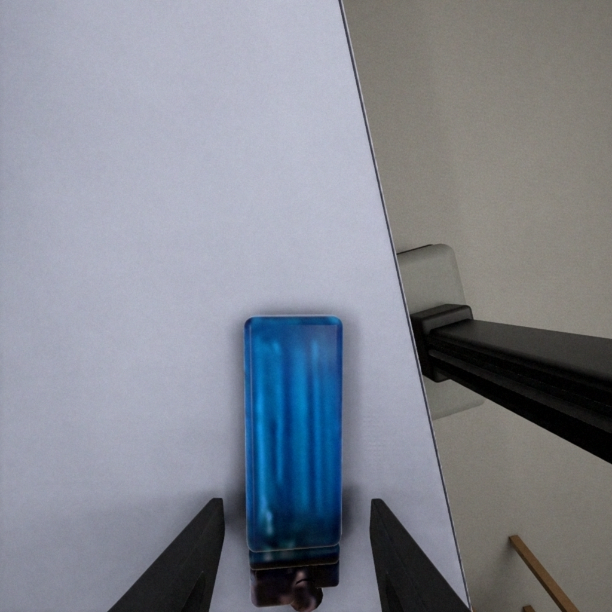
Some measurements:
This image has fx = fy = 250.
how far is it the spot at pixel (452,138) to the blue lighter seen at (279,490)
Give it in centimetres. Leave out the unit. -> 109.7
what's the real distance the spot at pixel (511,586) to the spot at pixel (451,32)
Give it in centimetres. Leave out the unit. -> 199.4
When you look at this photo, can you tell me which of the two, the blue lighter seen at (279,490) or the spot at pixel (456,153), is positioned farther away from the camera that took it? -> spot at pixel (456,153)
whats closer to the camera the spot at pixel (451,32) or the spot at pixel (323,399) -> spot at pixel (323,399)
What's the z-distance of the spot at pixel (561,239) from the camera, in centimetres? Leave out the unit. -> 87.8
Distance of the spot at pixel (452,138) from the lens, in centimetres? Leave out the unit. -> 82.9
